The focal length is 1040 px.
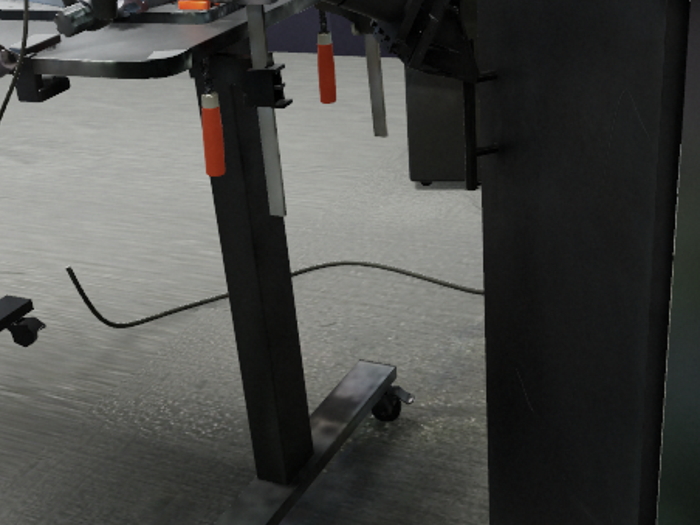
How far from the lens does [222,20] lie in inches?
41.87

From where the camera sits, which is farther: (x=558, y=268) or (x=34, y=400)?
(x=34, y=400)

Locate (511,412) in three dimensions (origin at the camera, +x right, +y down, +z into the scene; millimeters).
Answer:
(182, 170, 1184)

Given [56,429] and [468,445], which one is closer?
[468,445]

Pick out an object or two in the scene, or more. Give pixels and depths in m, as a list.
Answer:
- cabinet door [555,293]: 1.021 m

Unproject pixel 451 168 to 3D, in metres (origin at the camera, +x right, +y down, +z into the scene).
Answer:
(0.250, -0.234, 2.602)

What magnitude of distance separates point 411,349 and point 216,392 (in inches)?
14.53

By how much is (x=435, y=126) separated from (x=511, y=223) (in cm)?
151.2

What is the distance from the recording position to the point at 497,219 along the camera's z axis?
1.109 meters

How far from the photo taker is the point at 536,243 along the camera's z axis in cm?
103.6

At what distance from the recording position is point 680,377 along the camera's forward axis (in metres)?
0.886

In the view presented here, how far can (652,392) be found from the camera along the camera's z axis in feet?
2.970

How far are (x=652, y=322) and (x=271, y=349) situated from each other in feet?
1.990

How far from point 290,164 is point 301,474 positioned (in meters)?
1.535

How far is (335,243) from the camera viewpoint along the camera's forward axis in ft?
7.837

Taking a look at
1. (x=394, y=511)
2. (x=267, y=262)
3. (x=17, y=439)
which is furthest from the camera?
(x=17, y=439)

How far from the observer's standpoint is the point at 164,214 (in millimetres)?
2634

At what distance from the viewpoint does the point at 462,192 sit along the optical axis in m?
2.607
